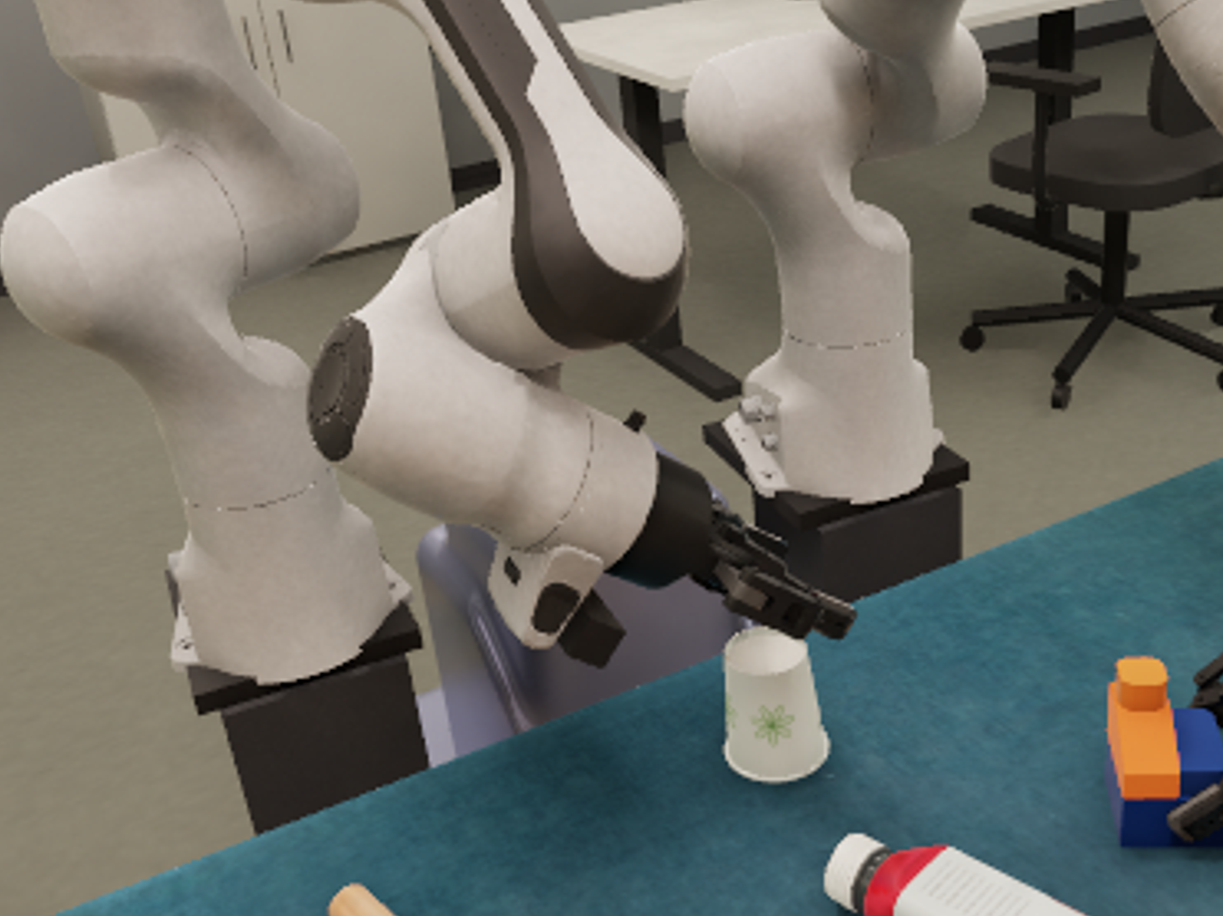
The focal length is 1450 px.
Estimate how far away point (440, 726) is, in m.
1.618
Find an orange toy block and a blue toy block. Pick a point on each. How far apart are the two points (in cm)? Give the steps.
Orange toy block: pixel (1158, 766), depth: about 84.9 cm
Blue toy block: pixel (1201, 772), depth: about 84.6 cm
Gap across the image: about 2.4 cm
Depth gap = 84.9 - 84.6 = 0.3 cm
Straight-line distance = sqrt(gap across the image^2 + depth gap^2) = sqrt(2.4^2 + 0.3^2) = 2.4 cm
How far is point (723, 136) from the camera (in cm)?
109.5
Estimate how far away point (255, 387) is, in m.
0.997
